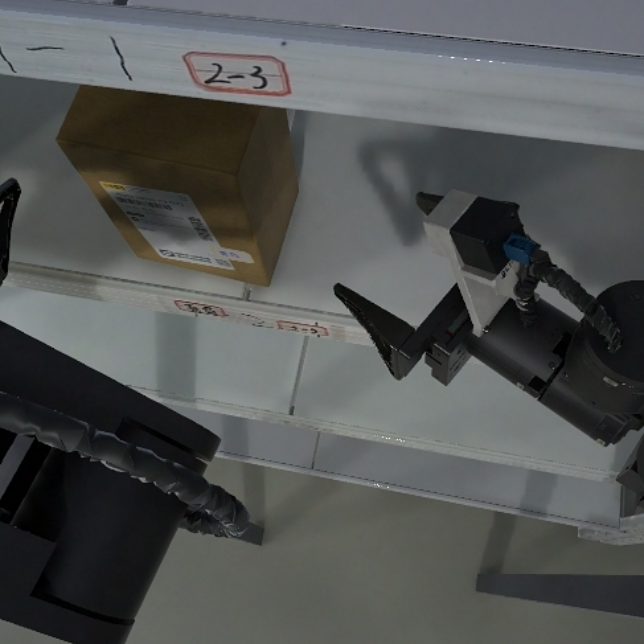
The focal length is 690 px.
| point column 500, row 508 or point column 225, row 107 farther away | Point column 500, row 508 |
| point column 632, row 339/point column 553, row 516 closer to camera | Point column 632, row 339 |
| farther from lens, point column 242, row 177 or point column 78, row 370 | Point column 242, row 177 |
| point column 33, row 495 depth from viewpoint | 10.5 inches |
